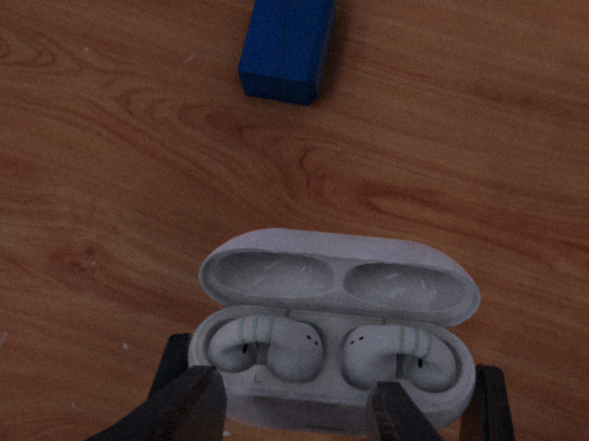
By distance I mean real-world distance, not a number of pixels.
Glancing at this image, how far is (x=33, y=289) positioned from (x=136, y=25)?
0.561ft

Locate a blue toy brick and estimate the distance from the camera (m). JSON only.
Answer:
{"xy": [287, 25], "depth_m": 0.420}

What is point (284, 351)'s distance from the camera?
0.168 metres

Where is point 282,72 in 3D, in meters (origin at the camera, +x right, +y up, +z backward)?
(-0.006, 0.082, -0.412)

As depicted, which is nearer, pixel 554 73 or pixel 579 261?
pixel 579 261

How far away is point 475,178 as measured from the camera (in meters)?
0.419

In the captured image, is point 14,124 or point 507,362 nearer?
point 507,362

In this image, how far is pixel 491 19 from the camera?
44.6cm

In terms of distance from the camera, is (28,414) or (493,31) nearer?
(28,414)

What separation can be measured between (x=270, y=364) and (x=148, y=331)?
0.819 ft

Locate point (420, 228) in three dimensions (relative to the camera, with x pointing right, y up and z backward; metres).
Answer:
(0.070, -0.004, -0.414)

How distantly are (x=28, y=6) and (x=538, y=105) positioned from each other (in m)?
0.318

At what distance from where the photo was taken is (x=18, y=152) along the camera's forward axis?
446 millimetres

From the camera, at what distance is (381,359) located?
6.61 inches

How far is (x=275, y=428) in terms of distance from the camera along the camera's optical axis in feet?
0.596

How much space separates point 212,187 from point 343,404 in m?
0.276

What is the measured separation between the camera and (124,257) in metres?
0.423

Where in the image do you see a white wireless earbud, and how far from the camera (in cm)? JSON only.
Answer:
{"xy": [226, 347], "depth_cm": 17.1}

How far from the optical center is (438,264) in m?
0.168
